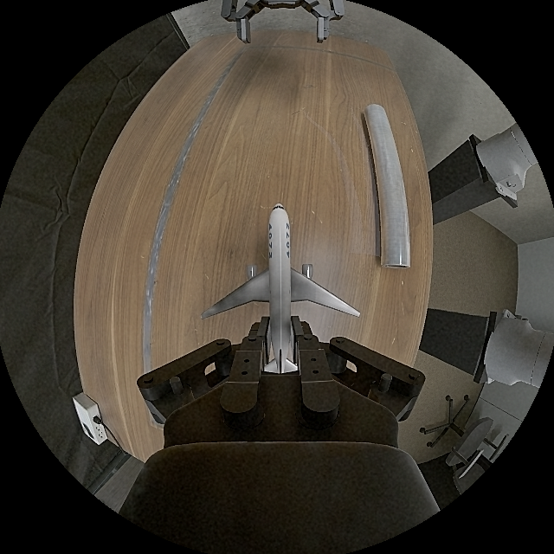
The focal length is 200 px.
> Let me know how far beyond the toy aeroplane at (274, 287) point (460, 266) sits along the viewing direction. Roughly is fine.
About 95 cm.
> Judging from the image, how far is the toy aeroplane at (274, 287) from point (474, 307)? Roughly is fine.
About 198 cm.
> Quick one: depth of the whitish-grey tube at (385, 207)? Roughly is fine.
About 24 cm.
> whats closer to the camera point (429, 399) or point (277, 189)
Point (277, 189).
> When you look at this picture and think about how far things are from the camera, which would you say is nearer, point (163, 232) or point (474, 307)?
Point (163, 232).
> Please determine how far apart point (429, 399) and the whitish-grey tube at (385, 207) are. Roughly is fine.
About 180 cm.
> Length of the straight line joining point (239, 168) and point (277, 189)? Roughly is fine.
About 8 cm.
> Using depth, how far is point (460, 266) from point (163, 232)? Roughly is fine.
About 185 cm.
